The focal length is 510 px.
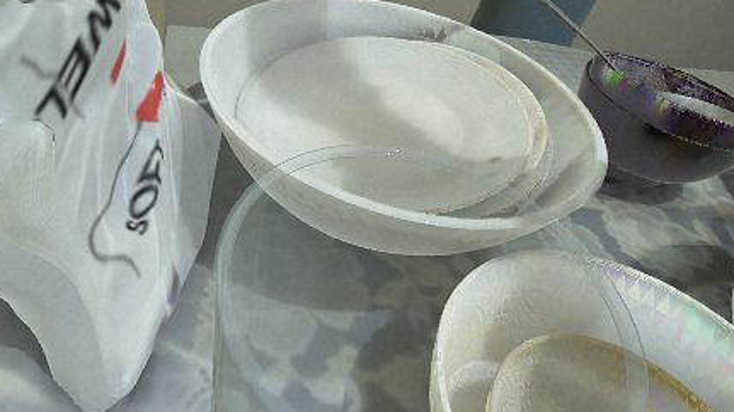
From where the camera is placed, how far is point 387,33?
13.13 inches

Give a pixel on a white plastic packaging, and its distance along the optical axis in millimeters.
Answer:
(63, 140), 162 millimeters

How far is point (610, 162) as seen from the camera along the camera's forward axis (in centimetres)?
38.0

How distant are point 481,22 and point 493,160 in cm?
70.5

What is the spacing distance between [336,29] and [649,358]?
0.785 ft

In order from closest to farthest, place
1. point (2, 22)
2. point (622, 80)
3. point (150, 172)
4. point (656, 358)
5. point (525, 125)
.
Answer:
point (2, 22)
point (150, 172)
point (656, 358)
point (525, 125)
point (622, 80)

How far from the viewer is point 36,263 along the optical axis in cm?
14.3

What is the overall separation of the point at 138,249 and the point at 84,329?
0.04m

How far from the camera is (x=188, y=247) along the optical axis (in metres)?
0.23

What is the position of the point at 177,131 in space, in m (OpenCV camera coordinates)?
(-0.102, -0.040, 0.254)

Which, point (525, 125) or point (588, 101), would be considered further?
point (588, 101)

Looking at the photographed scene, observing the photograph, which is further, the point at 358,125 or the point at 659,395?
the point at 358,125

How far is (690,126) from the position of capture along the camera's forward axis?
0.33m

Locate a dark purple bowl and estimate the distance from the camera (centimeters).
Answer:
(624, 89), 34.3 centimeters

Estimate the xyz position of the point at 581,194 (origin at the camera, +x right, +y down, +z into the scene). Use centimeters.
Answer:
(8.3, -0.5, 22.4)

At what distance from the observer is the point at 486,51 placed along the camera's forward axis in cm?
32.6

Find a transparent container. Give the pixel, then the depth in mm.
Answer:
(440, 291), 138 mm

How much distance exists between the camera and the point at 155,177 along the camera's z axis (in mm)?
206

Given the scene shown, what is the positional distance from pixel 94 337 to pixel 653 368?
206mm

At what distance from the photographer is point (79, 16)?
0.507 ft
